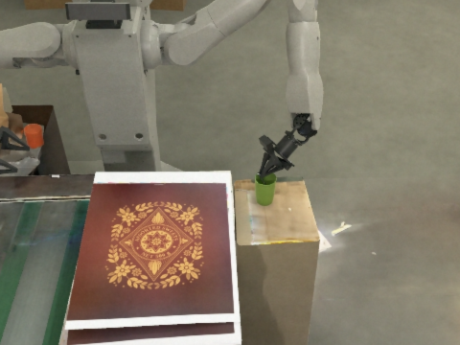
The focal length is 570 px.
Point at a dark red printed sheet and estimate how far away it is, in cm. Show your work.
Pixel: (174, 273)
Opposite edges: (79, 251), (234, 244)
Size in pixels = sqrt((234 - 79)**2 + (251 - 244)**2) = 155 px
True size ~ 38.6 cm
Distance from the camera = focal length * true size / size in pixels = 570 * 38.6 / 155 = 141.9 cm
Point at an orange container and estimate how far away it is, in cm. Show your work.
Pixel: (31, 132)
Opposite edges: (32, 123), (35, 148)
Size in pixels = sqrt((35 - 32)**2 + (148 - 123)**2) = 25 px
True size ~ 8.8 cm
Distance from the camera = focal length * true size / size in pixels = 570 * 8.8 / 25 = 200.6 cm
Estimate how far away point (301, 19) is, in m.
1.708
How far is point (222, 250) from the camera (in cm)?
145.2
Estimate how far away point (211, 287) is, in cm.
136.3
